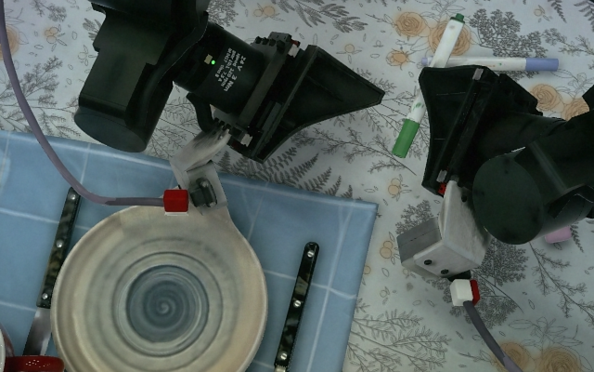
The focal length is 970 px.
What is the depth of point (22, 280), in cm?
86.9
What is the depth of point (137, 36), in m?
0.697
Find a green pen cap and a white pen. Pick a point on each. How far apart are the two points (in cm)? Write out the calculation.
Green pen cap: pixel (405, 145), depth ≈ 78.3 cm
White pen: pixel (456, 30), depth ≈ 78.9 cm
Difference in the image plane ≈ 10.3 cm
Depth difference = 78.9 - 78.3 = 0.6 cm
Straight-line distance = √(difference in the image plane² + depth difference²) = √(10.3² + 0.6²) = 10.3 cm
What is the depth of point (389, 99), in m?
0.917
